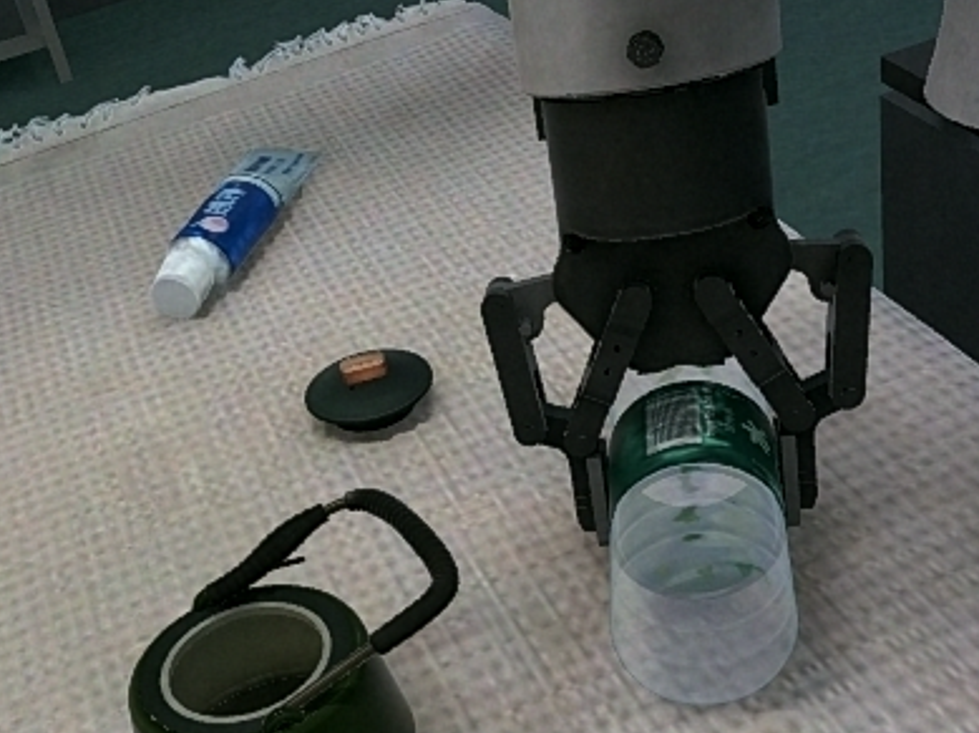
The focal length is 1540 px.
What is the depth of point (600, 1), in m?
0.47
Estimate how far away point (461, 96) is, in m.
1.00
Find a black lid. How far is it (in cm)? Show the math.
Pixel: (361, 406)
Edges: (309, 410), (432, 370)
Size in the image = √((432 - 309)² + (410 - 370)²) = 129 px
Physical size ≈ 6.0 cm
Depth = focal length · physical size / size in the image = 1540 · 6.0 / 129 = 71.6 cm
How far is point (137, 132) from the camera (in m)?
1.07
